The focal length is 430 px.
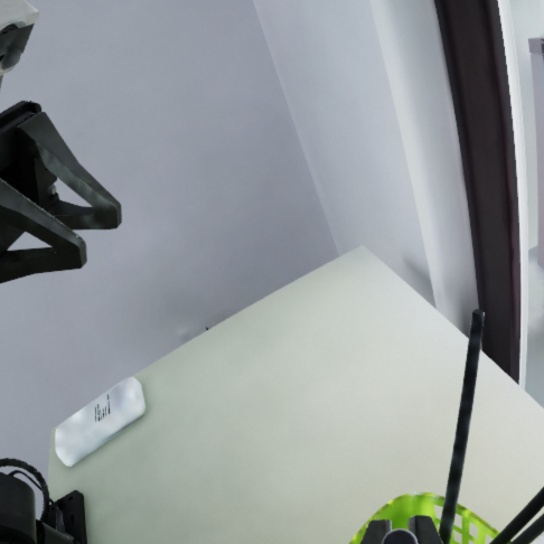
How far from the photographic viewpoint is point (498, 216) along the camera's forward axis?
594 millimetres

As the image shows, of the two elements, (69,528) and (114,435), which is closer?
(69,528)

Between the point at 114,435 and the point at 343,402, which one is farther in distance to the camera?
the point at 114,435

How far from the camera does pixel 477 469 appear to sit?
31.6 centimetres

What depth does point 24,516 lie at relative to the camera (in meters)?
0.340

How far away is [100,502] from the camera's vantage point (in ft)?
1.531

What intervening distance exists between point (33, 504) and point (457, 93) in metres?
0.752

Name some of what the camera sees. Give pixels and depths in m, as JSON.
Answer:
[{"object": "white rounded slab", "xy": [113, 414], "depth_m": 0.547}]

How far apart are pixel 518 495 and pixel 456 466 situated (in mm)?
192

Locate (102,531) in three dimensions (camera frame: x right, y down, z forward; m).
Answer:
(-0.226, 0.294, 0.429)

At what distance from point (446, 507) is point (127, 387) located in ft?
1.618

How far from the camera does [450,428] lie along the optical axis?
361 mm

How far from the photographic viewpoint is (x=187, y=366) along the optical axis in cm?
60.4

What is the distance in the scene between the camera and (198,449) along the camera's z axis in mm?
472

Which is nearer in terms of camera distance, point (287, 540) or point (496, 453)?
point (496, 453)

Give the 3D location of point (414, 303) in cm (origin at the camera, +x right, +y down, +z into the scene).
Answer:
(18.0, 3.9, 51.9)

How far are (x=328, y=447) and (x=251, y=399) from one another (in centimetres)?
13.0

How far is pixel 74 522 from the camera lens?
0.444 m
